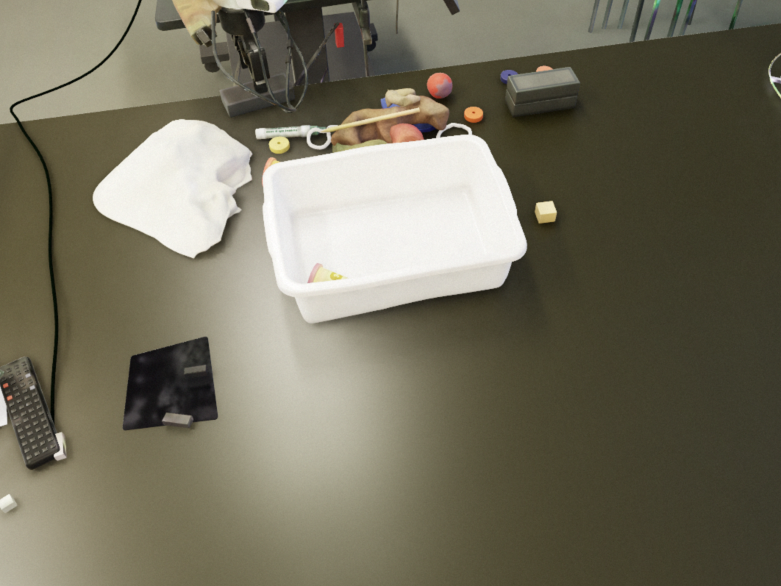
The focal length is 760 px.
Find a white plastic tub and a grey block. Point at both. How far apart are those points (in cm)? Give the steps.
White plastic tub: pixel (428, 245), depth ~ 121.6 cm
Grey block: pixel (546, 104), depth ~ 142.5 cm
Difference across the image ~ 34.5 cm
Depth difference = 142.5 - 121.6 = 20.9 cm
Total distance = sqrt(difference across the image**2 + depth difference**2) = sqrt(34.5**2 + 20.9**2) = 40.3 cm
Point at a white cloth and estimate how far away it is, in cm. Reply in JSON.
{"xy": [197, 193], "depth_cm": 121.9}
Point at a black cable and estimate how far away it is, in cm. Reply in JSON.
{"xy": [54, 357], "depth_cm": 105.1}
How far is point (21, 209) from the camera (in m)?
1.25
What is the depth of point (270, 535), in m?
0.92
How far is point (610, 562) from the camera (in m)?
0.91
